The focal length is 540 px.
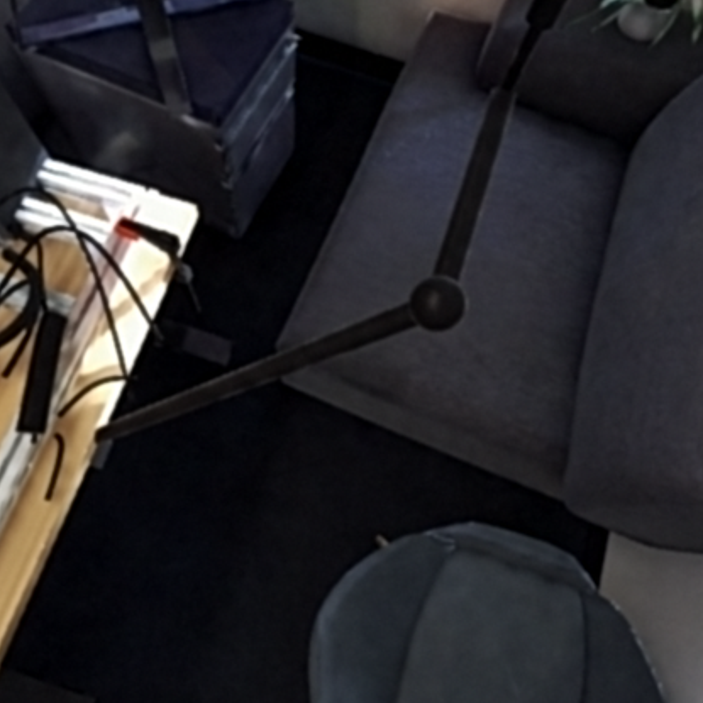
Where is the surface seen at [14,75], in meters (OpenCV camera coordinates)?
(-1.040, -0.865, 1.445)

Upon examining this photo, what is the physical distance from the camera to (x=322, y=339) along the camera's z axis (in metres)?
0.475

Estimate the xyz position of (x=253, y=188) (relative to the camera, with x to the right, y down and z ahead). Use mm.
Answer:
(-308, -504, 1498)

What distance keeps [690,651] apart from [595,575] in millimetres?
368

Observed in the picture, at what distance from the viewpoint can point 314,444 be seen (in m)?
1.501

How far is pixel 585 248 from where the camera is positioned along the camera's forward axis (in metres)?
1.333

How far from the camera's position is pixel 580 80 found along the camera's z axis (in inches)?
51.56

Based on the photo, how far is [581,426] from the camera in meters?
1.140

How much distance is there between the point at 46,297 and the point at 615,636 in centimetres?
113.5

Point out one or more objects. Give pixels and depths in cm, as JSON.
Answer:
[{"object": "potted plant", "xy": [639, 19], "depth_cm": 123.3}]

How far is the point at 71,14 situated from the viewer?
1.096m

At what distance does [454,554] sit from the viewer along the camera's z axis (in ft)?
3.800

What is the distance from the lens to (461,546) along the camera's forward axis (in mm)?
1165
